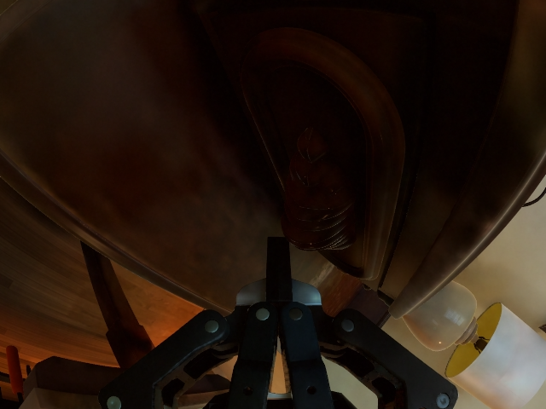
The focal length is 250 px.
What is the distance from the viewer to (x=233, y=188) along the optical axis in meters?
0.14

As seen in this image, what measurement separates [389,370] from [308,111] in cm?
9.1

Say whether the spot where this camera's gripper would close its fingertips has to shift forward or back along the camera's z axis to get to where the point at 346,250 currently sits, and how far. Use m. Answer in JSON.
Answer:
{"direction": "forward", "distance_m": 0.020}

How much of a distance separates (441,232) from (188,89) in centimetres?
11.0

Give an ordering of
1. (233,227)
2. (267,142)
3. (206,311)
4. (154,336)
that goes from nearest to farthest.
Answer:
(206,311), (267,142), (233,227), (154,336)

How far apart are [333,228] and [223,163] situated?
6.6 centimetres

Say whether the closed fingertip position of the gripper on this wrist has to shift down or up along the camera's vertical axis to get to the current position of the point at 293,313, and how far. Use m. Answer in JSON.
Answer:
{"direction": "down", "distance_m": 0.017}

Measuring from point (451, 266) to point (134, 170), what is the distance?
12.8 cm

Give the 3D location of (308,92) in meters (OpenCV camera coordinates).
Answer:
(0.011, -0.034, 0.071)

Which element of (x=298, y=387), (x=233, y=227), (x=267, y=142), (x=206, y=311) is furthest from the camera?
(x=233, y=227)

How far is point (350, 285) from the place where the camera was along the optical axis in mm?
531

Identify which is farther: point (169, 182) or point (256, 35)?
point (169, 182)

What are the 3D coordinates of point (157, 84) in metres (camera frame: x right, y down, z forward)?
(-0.046, -0.048, 0.086)

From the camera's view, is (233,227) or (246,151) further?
(233,227)

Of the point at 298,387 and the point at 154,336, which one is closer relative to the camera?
the point at 298,387

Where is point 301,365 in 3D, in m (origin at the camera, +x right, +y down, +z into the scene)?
(0.009, 0.051, 0.068)

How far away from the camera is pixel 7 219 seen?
1.854 feet

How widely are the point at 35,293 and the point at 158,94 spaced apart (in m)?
1.30

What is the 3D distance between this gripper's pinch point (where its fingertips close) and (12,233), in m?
1.10

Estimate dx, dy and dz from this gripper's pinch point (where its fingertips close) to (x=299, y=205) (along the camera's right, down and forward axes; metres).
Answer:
(0.009, -0.023, -0.025)

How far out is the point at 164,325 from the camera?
1.48 m

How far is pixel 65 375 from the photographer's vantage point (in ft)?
0.63

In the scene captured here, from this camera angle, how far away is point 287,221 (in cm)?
11.3

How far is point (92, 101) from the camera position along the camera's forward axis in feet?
0.23

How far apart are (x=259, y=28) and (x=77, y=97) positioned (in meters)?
0.07

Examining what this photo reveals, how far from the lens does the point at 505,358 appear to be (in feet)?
1.25

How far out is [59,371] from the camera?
18.8cm
